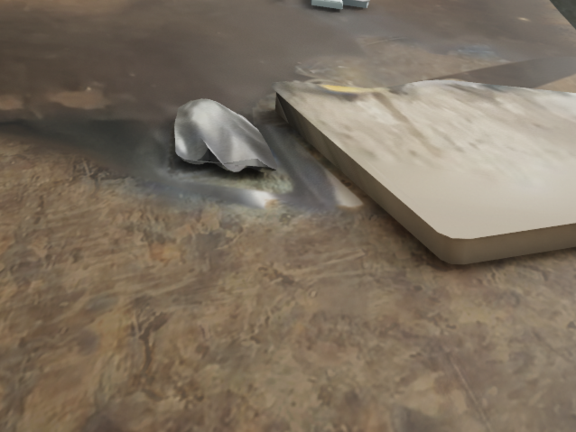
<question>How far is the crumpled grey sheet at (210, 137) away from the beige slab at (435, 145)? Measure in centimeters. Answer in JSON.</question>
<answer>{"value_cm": 15}</answer>
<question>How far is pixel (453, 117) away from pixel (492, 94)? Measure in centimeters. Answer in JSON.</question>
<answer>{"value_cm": 6}</answer>
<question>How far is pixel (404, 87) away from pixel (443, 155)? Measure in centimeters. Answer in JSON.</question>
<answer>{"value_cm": 13}</answer>
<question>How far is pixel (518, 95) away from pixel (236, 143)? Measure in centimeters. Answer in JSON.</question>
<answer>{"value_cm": 23}</answer>
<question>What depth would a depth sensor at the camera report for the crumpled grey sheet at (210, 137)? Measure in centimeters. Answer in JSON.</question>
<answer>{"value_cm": 111}</answer>
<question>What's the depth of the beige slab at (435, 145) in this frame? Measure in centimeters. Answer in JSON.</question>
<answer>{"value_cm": 111}</answer>
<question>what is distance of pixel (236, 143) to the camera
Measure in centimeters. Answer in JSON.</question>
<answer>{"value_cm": 110}</answer>
